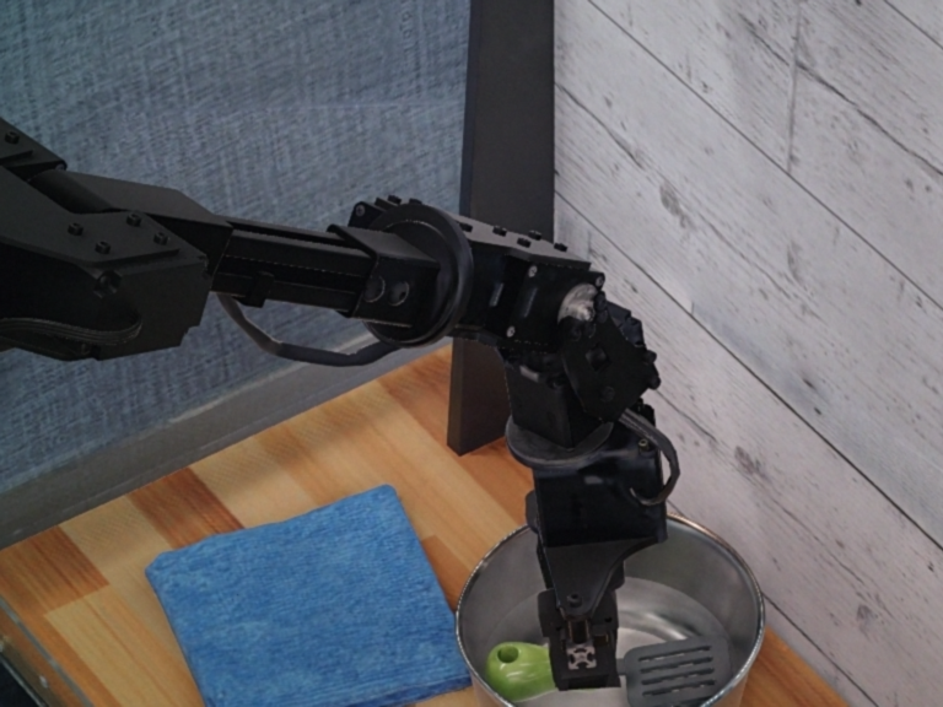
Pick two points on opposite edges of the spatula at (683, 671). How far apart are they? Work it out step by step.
Real span ≈ 4.1 cm
Edges: (625, 681), (731, 663)
Span in pixels = √((731 - 625)² + (681 - 663)²) = 108 px
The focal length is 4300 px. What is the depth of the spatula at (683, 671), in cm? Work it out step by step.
Depth = focal length · real span / span in pixels = 4300 · 4.1 / 108 = 163.2 cm
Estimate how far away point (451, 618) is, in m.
1.654
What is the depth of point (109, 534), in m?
1.696
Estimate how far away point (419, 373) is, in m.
1.768
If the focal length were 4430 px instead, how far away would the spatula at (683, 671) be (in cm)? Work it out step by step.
Depth = focal length · real span / span in pixels = 4430 · 4.1 / 108 = 168.2 cm
